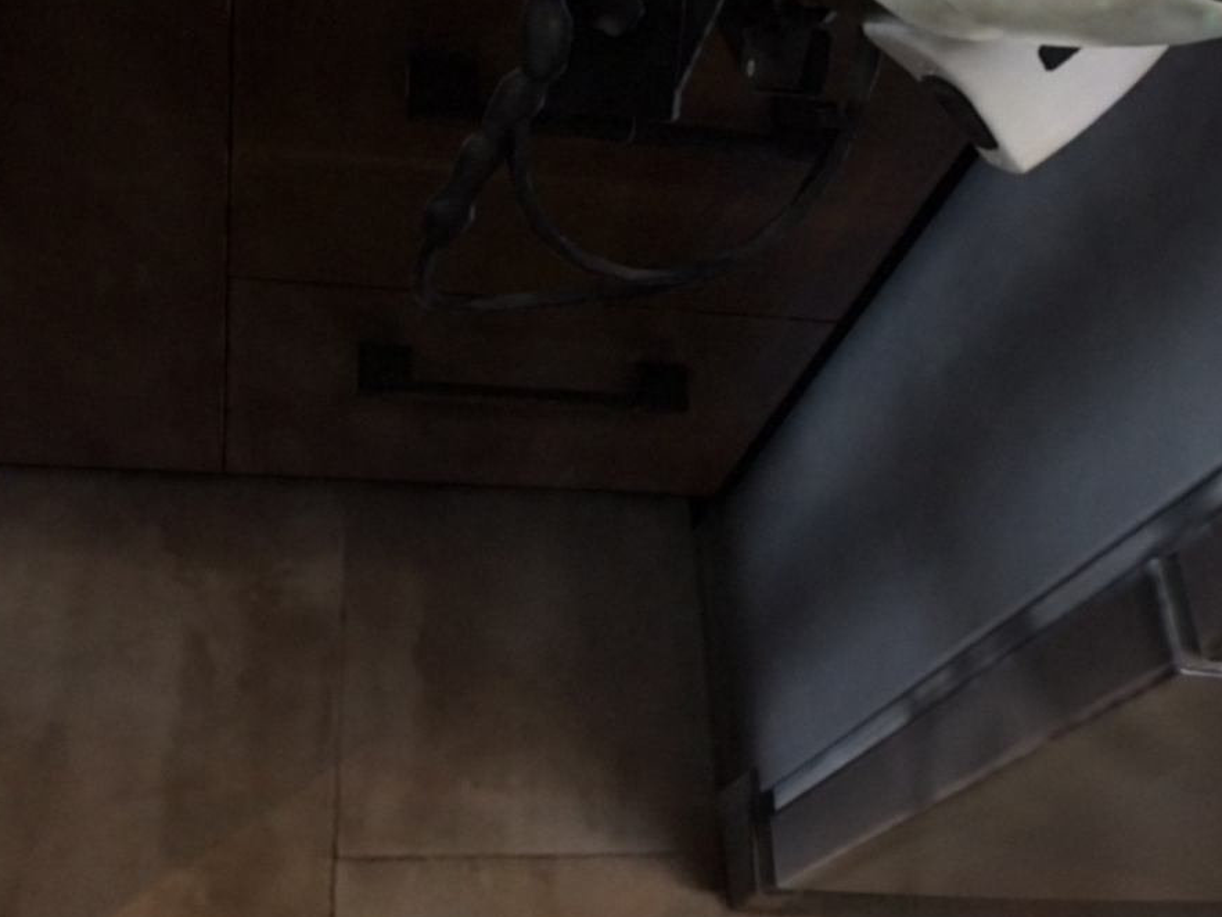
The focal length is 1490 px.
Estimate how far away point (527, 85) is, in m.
0.402
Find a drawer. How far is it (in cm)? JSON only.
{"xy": [498, 401], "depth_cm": 96.9}
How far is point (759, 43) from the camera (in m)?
0.515
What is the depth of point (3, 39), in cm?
69.3
